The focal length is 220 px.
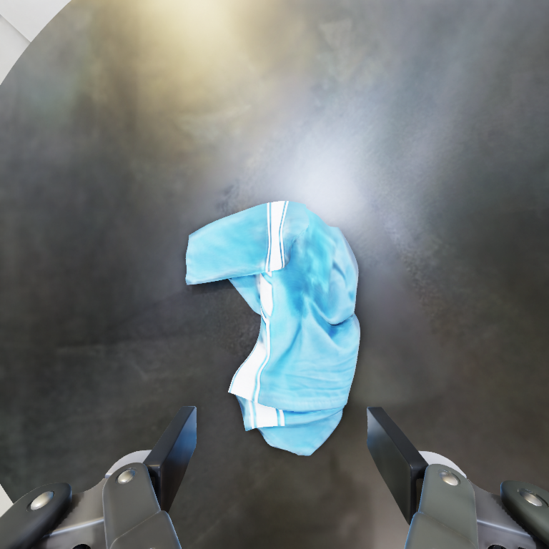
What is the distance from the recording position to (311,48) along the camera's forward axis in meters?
0.33

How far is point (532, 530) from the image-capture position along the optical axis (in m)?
0.06

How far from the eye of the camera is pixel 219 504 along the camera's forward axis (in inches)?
10.96

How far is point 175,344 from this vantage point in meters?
0.31

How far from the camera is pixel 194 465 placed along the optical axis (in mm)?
287

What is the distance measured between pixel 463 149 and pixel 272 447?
1.468 ft

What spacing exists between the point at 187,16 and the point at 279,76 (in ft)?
0.66

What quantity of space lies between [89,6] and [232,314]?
60.4 centimetres

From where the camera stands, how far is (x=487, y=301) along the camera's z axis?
262 mm

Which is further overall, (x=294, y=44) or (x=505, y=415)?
(x=294, y=44)

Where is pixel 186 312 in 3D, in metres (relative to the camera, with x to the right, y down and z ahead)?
(-0.122, 0.053, 0.311)

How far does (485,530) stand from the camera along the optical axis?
61 millimetres

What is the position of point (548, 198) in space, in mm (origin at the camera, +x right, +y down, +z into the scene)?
(326, -91, 264)

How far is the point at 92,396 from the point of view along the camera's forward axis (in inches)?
12.46

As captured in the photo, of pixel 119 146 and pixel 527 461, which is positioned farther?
pixel 119 146

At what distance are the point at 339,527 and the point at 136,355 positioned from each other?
330 mm

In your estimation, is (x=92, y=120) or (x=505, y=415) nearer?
(x=505, y=415)

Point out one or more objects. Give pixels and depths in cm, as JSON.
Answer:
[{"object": "blue kitchen towel", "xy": [302, 394], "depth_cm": 25.1}]
